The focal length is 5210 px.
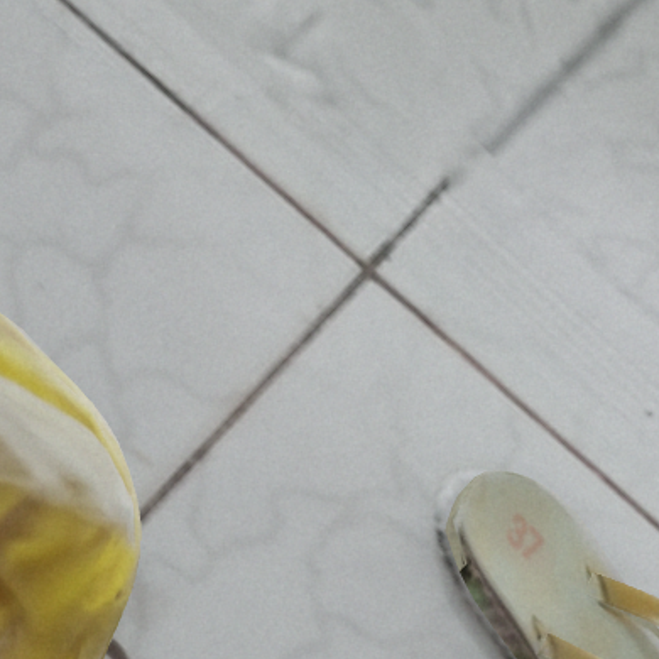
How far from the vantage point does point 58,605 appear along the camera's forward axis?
2.402 m

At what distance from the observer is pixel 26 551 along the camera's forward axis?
237.6 cm

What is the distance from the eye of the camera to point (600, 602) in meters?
2.638

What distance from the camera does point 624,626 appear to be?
263.7 centimetres

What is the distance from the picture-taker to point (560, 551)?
2.643 meters

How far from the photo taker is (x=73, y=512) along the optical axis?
238.1 cm

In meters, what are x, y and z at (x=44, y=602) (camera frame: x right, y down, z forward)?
(-0.131, 0.125, 2.392)

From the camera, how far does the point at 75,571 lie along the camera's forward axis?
239.7 centimetres

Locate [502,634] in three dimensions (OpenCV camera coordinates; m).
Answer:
(0.087, 0.153, 2.607)

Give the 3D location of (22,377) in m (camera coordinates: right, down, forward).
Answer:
(-0.141, 0.022, 2.391)

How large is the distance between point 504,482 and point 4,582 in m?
0.369

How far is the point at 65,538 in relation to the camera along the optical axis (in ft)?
7.822

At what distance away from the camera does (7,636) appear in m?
2.377
